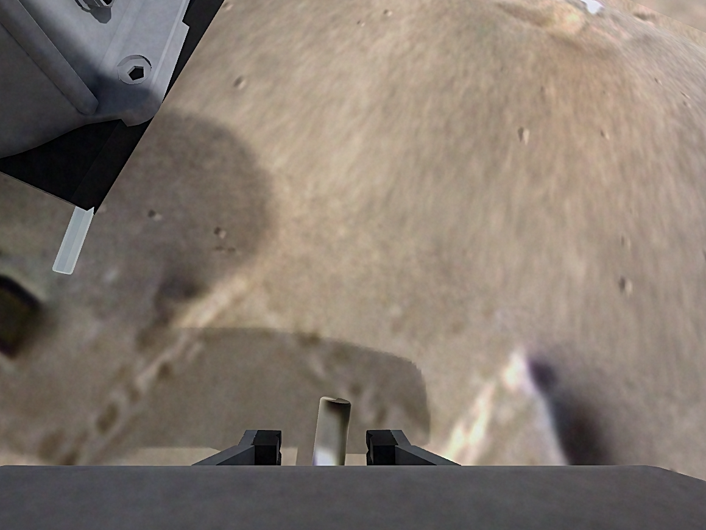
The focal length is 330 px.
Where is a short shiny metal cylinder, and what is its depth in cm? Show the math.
Location: (334, 419)
Edges: (316, 430), (347, 434)
Span in pixels = sqrt((347 - 316)**2 + (434 - 430)**2) = 31 px
Physical span ~ 1.4 cm
Depth = focal length * physical span / span in pixels = 330 * 1.4 / 31 = 14.9 cm
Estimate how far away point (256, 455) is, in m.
0.121
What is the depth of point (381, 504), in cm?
7.3
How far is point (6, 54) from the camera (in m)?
0.121
